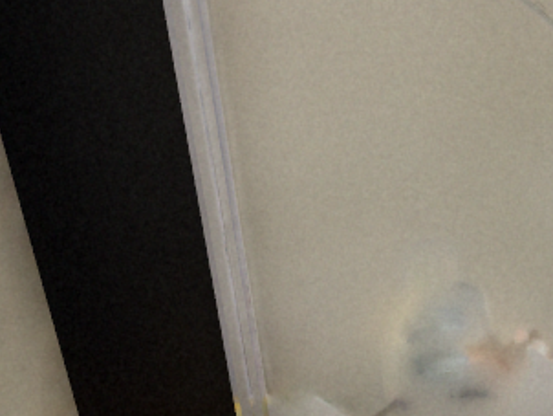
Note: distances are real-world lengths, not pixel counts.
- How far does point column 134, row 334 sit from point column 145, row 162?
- Around 127 mm.
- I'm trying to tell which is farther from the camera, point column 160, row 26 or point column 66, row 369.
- My answer is point column 66, row 369.
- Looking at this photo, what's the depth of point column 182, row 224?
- Close to 667 mm.
